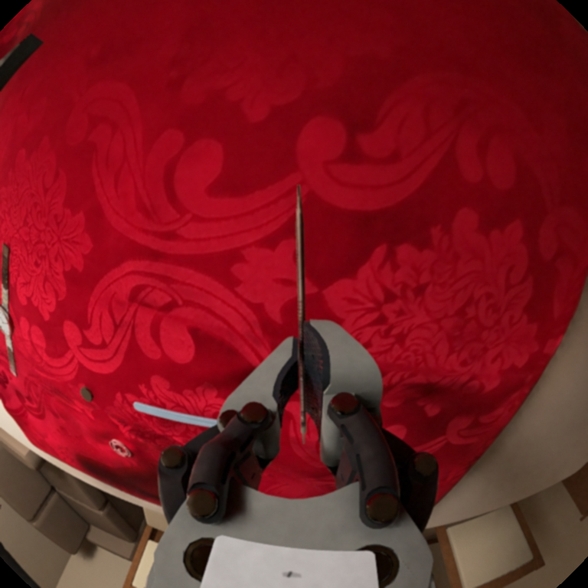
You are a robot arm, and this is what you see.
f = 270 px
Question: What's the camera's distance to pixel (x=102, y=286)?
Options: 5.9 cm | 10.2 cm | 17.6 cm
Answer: 17.6 cm

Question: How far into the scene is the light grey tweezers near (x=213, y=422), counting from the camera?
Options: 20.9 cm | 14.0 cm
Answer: 20.9 cm

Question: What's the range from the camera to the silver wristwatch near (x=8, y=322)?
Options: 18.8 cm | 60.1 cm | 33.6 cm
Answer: 18.8 cm

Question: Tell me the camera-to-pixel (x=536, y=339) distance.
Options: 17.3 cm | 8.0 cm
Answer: 17.3 cm

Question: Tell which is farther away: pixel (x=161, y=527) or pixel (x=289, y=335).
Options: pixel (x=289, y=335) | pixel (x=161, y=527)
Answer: pixel (x=161, y=527)

